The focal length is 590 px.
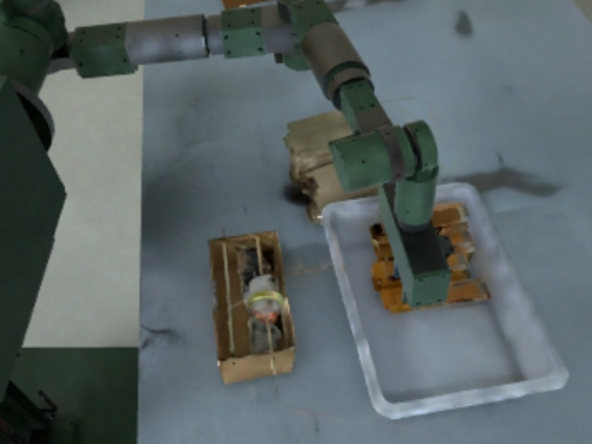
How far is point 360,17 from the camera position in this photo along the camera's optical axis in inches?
52.70

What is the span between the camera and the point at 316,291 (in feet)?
3.06

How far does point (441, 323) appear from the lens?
89.5cm

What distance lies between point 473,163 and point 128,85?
1.68 metres

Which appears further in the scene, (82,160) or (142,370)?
(82,160)

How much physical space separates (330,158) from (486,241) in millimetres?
277

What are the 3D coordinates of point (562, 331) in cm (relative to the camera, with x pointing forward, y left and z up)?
(88.8, -37.2, -15.0)

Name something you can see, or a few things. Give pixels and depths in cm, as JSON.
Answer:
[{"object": "white plastic tub", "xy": [516, 363], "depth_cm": 85.9}]

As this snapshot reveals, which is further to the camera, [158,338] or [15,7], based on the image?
[158,338]

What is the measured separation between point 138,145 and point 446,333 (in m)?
1.55

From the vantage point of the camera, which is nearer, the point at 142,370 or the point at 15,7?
the point at 15,7

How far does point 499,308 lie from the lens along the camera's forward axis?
2.897 ft

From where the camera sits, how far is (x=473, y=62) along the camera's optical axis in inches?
48.47

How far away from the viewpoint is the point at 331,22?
0.73 m

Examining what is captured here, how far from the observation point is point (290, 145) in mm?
989

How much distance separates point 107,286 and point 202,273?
0.95 metres

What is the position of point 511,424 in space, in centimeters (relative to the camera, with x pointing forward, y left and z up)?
(81.7, -27.3, -25.5)

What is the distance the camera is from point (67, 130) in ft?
7.21
